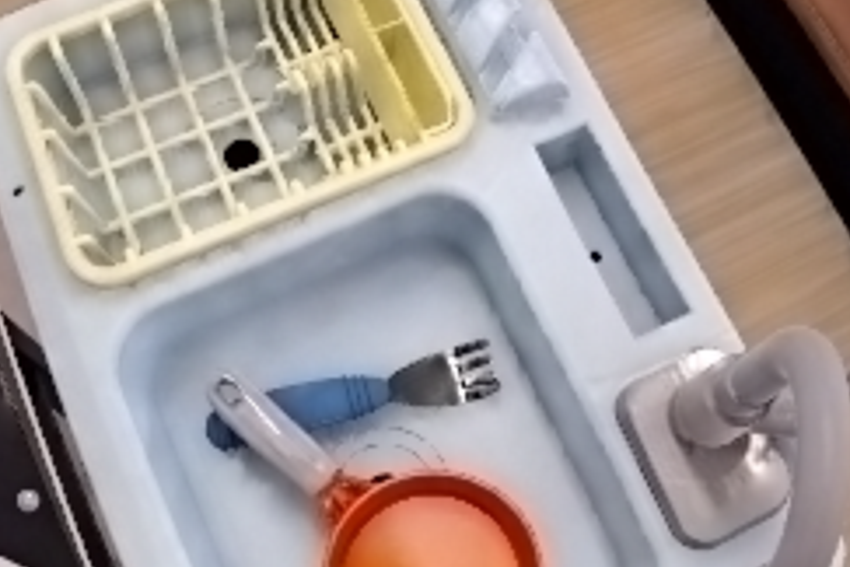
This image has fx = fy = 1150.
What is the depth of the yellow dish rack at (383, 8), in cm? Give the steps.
True size ≈ 18.9 cm
Edge pixels: (35, 177), (429, 19)
Size in pixels = sqrt((429 - 35)^2 + (177 - 19)^2) = 424 px
Distance = focal length * true size / size in pixels = 1150 * 18.9 / 424 = 51.3 cm
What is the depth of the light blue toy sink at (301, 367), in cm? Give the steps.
True size ≈ 26.5 cm
Edge pixels: (80, 460), (667, 215)
Size in pixels = sqrt((667 - 80)^2 + (460 - 215)^2) = 636 px
Distance = focal length * true size / size in pixels = 1150 * 26.5 / 636 = 47.9 cm
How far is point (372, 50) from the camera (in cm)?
51.4
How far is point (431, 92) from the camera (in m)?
0.508
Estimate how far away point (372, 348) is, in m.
0.523
